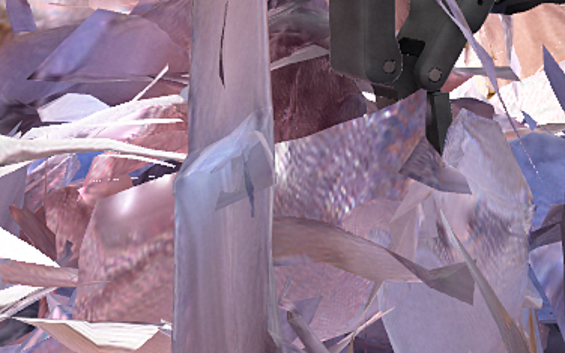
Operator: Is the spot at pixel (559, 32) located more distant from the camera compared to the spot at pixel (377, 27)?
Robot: Yep
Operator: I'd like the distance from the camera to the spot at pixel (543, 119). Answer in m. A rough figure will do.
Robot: 1.9
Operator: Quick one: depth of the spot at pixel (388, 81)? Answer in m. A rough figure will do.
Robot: 1.6
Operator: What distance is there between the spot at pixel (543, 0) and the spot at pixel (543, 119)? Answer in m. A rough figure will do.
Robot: 0.3
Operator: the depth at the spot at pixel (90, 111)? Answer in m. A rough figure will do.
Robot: 1.7
